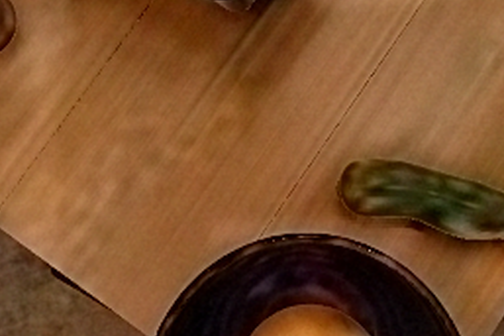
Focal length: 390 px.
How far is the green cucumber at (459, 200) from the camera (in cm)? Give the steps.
Physical size ≈ 3.3 cm
Opposite edges: (452, 235), (465, 178)
Size in pixels = √((465 - 452)² + (235 - 178)²) = 58 px
Distance = focal length · physical size / size in pixels = 390 · 3.3 / 58 = 22.2 cm
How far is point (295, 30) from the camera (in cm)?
25.8
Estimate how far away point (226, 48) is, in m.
0.257
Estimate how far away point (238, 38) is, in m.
0.258
